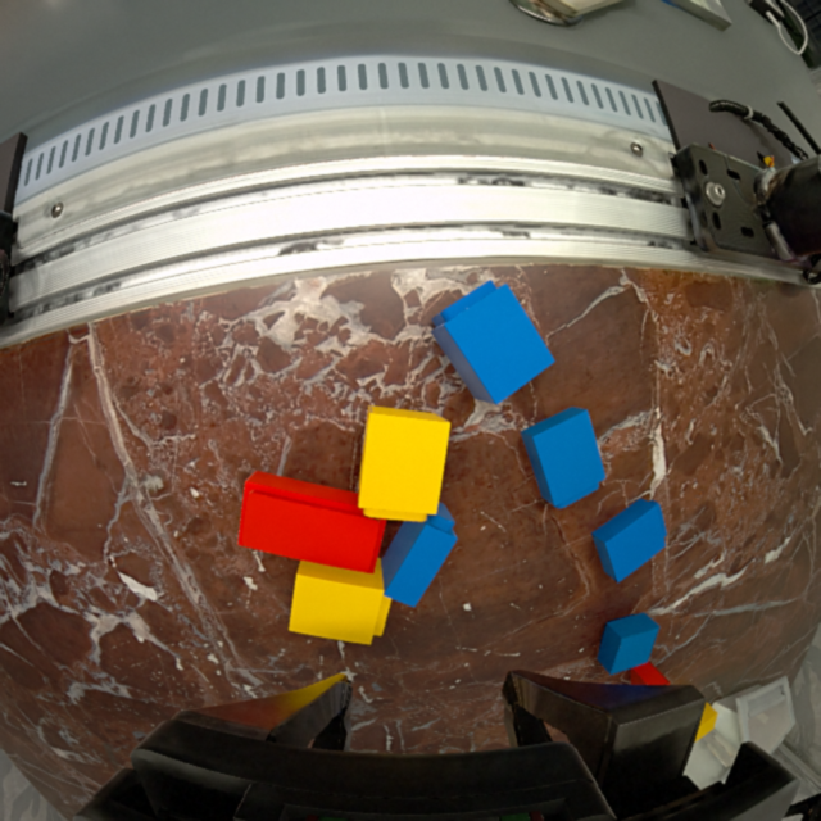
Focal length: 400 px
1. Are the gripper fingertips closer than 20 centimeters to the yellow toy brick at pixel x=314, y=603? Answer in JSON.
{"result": true}
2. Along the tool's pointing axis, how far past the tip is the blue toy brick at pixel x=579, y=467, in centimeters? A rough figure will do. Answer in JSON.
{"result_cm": 6}
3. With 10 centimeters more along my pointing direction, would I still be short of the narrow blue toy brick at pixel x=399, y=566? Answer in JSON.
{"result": false}
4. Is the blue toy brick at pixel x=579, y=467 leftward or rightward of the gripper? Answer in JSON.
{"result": "right"}
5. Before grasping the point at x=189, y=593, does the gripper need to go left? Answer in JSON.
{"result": true}
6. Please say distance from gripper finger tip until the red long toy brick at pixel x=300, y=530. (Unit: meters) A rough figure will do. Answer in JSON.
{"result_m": 0.08}
